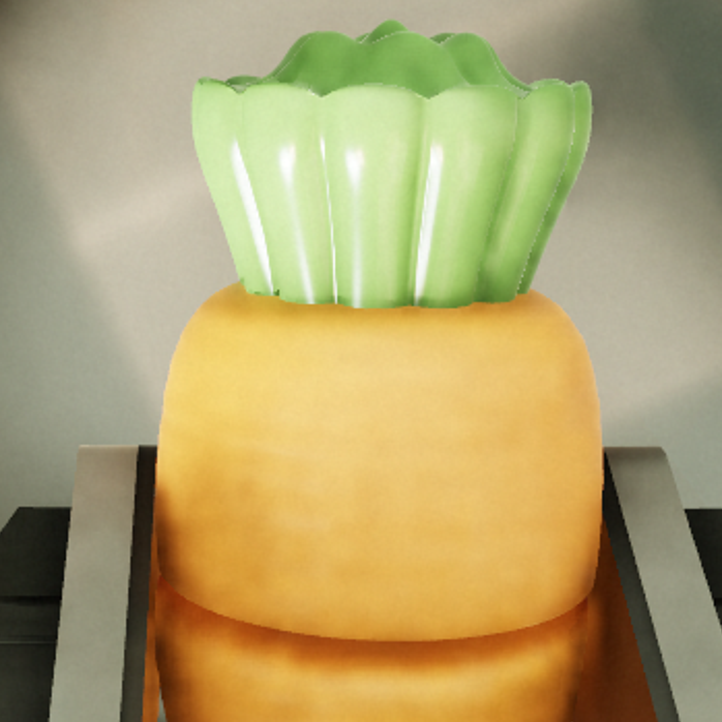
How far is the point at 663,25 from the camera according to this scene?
0.626 feet

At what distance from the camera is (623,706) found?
5.21 inches

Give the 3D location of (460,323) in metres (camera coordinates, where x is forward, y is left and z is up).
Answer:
(0.128, -0.007, 0.003)

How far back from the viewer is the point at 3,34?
179mm

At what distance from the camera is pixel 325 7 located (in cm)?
18.3

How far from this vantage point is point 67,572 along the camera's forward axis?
5.14 inches

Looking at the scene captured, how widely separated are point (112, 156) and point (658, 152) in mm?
62

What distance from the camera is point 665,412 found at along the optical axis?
0.716ft

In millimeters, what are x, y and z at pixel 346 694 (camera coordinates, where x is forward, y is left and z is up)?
(127, 1, -25)

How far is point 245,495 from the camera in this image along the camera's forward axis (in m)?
0.128

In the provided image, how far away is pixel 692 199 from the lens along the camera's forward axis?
20.3 cm

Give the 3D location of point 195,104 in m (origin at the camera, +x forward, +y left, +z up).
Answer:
(0.136, 0.013, 0.020)

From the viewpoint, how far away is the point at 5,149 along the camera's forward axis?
0.186 meters
